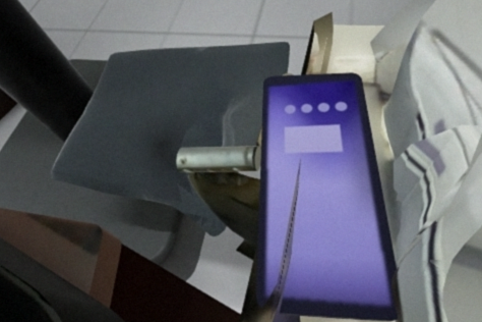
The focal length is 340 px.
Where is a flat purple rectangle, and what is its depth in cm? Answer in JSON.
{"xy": [358, 233], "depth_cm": 19.6}
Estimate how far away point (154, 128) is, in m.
0.571
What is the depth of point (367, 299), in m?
0.178
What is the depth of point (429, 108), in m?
0.180
